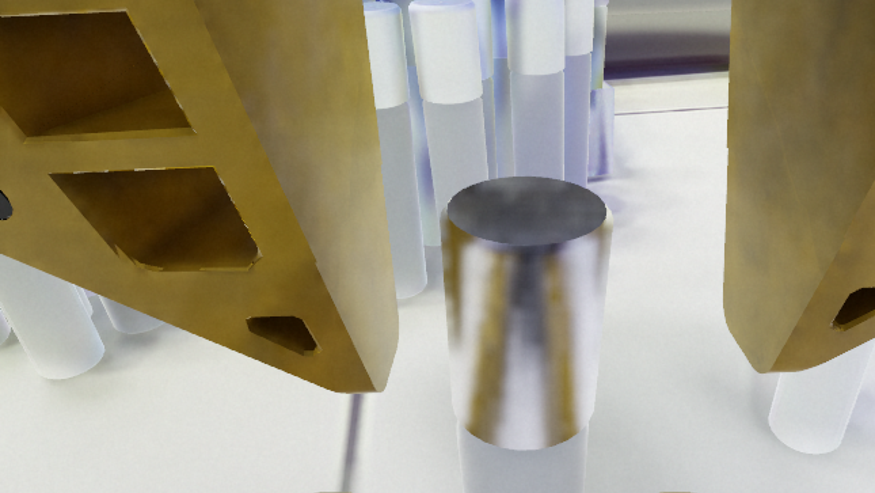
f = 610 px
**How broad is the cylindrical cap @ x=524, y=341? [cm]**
1.5

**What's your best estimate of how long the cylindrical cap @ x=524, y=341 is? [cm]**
2.7

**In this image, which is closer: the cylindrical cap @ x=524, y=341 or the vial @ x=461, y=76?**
cylindrical cap

